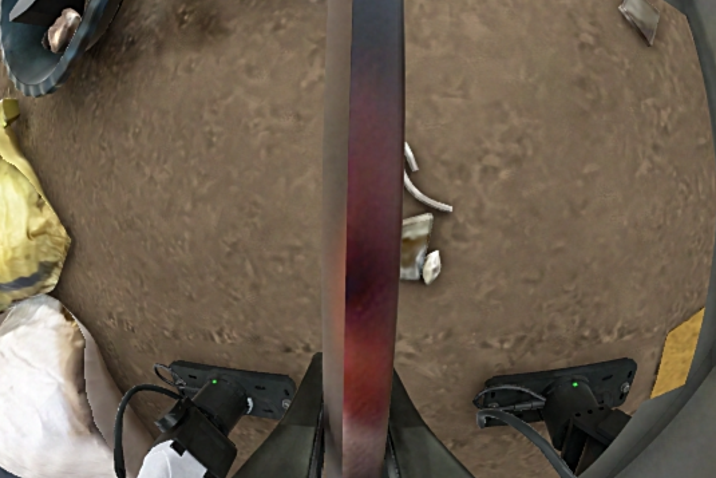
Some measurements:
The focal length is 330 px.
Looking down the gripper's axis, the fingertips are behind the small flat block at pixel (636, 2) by 214 millimetres.
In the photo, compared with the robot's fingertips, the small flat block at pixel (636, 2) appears higher.
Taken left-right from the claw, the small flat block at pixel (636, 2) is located 289 millimetres right.
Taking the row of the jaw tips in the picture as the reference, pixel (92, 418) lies below it.
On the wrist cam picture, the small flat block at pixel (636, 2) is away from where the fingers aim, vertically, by 200 millimetres up.
